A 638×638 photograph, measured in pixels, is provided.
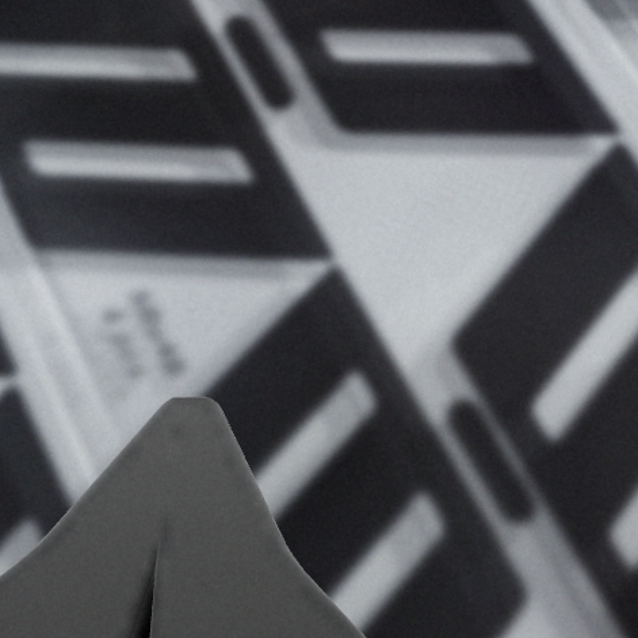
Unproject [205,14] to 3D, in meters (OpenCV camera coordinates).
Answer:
(-0.024, -0.063, 0.210)

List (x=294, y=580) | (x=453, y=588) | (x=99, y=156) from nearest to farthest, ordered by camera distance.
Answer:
(x=294, y=580)
(x=453, y=588)
(x=99, y=156)

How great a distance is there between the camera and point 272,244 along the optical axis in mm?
193

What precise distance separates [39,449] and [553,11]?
0.451 feet

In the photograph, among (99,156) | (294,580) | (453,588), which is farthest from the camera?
(99,156)

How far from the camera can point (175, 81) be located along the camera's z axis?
0.667 ft

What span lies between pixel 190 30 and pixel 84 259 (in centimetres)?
5.5

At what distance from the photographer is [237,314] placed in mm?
187

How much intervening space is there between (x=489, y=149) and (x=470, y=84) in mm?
15

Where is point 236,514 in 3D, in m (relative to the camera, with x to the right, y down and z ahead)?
(-0.005, 0.012, 0.063)

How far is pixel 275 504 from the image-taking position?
0.175m

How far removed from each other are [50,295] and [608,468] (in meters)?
0.104

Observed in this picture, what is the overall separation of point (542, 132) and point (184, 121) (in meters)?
0.071

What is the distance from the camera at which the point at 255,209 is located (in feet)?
0.642

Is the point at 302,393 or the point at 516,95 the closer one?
the point at 302,393

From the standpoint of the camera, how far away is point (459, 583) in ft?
0.568

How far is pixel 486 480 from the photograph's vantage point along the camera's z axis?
0.180 metres

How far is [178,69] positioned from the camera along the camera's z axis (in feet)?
0.670

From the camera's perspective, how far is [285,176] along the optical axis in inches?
7.83

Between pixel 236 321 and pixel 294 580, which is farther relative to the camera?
pixel 236 321

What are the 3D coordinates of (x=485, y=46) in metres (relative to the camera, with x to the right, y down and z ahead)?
(0.034, -0.056, 0.213)

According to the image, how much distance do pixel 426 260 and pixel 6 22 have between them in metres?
0.097

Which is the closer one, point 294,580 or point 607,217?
point 294,580
